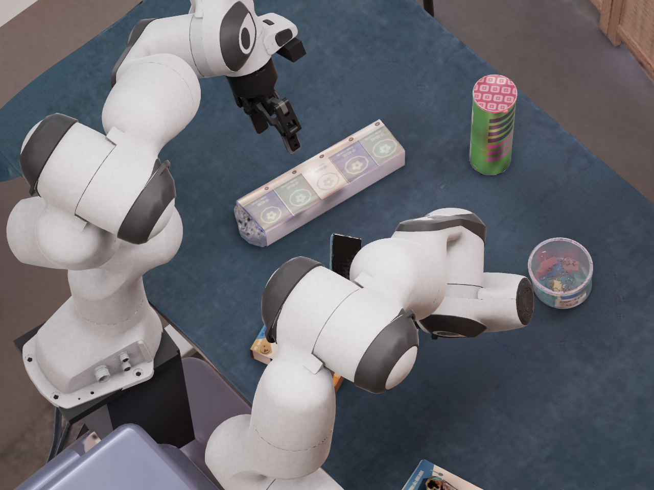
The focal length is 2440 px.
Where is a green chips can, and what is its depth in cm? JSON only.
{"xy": [494, 147], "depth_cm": 393.1}
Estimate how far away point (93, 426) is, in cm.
411.6
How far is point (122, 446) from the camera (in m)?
3.757
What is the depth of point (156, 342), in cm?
384.4
